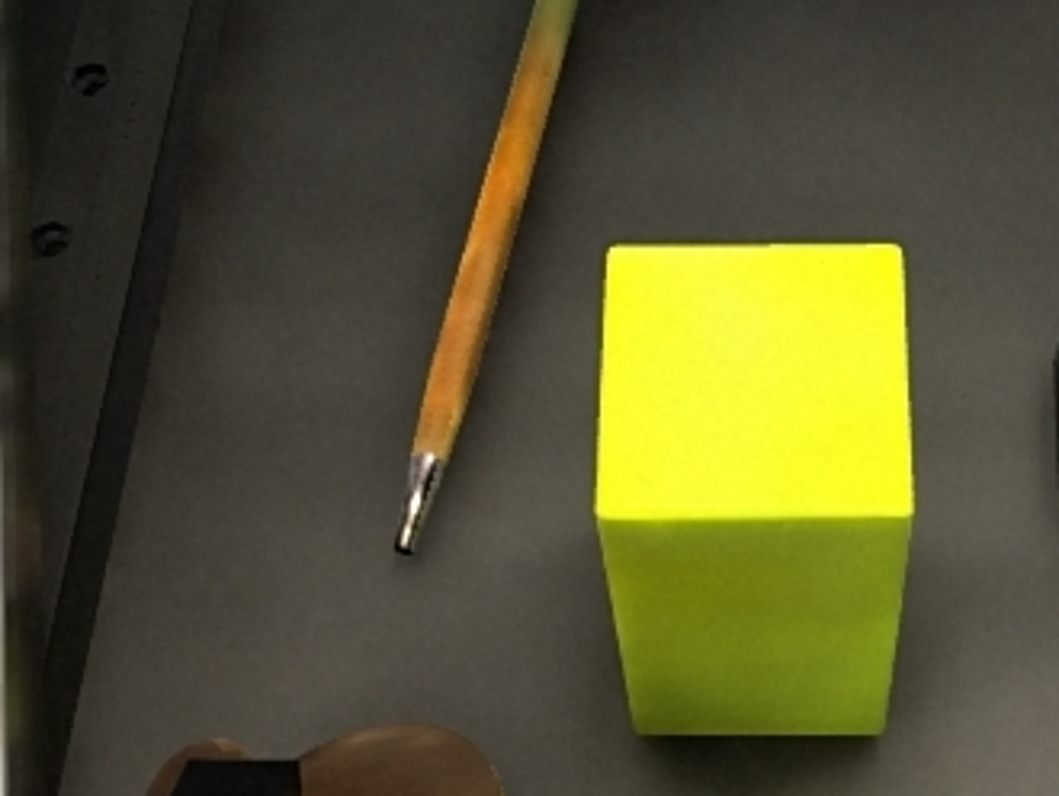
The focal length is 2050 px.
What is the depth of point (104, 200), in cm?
26.3
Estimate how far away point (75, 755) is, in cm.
23.7
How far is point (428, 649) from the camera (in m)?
0.243
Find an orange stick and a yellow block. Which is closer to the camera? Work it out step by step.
Orange stick: at (415, 505), depth ≈ 24.8 cm
Yellow block: at (800, 537), depth ≈ 18.9 cm
Compare the depths: 18.9 < 24.8
Answer: yellow block
